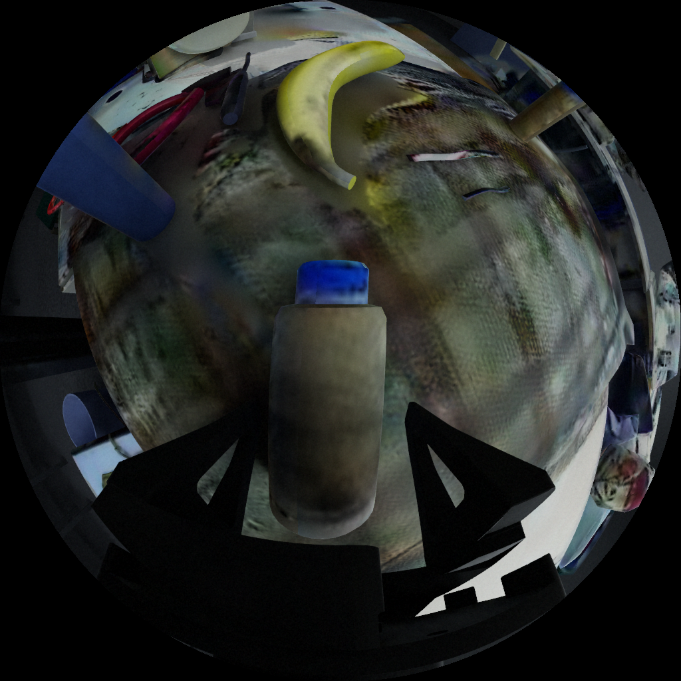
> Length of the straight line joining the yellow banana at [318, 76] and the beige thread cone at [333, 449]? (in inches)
Taking depth into account, the yellow banana at [318, 76] and the beige thread cone at [333, 449] are 8.2 inches apart.
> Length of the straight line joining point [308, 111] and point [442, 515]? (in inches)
Taking depth into account, point [308, 111] and point [442, 515] are 8.5 inches apart.
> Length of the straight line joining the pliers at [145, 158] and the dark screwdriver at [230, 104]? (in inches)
Taking depth into account, the pliers at [145, 158] and the dark screwdriver at [230, 104] are 2.7 inches apart.
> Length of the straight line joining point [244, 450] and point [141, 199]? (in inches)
Taking depth into account, point [244, 450] and point [141, 199] are 5.3 inches apart.
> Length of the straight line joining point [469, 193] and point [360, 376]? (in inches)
Taking depth into account, point [469, 193] and point [360, 376] are 6.6 inches apart.
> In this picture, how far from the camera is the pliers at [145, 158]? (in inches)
The camera is separated from the pliers at [145, 158] by 3.2 inches.
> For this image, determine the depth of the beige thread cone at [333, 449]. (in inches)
Along the camera's viewing axis, the beige thread cone at [333, 449] is 3.3 inches out.
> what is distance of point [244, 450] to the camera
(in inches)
The distance from the camera to point [244, 450] is 3.7 inches.
